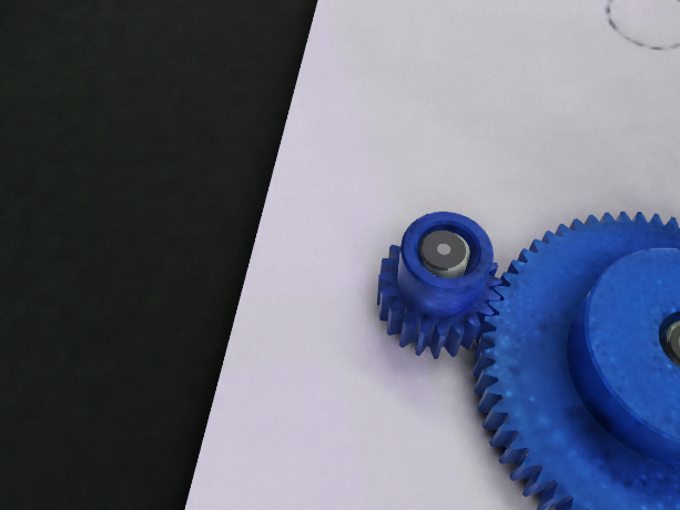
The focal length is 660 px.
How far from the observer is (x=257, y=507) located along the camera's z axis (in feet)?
0.348

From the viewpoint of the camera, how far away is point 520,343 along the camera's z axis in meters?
0.109

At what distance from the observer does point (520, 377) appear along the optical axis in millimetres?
106

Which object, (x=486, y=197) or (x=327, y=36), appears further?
(x=327, y=36)

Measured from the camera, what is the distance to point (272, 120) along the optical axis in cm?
15.7

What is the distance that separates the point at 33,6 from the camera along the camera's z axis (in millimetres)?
182

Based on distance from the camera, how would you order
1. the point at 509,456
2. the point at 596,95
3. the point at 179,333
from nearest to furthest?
the point at 509,456, the point at 179,333, the point at 596,95

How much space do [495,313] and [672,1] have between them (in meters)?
0.110

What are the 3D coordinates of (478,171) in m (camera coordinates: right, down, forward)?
(0.030, -0.018, 0.140)

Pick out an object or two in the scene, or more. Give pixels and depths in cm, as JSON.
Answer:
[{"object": "blue gear", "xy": [422, 310], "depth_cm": 11.1}]

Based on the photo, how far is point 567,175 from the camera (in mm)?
139

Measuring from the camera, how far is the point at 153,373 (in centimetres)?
12.6

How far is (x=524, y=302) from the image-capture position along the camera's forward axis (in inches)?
4.45

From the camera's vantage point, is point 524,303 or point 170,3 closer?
point 524,303

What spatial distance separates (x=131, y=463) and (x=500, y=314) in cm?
7.0

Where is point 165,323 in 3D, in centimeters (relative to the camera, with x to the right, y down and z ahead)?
(-3.4, 1.3, 13.1)

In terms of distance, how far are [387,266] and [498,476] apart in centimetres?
4.1

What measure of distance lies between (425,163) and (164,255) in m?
0.058
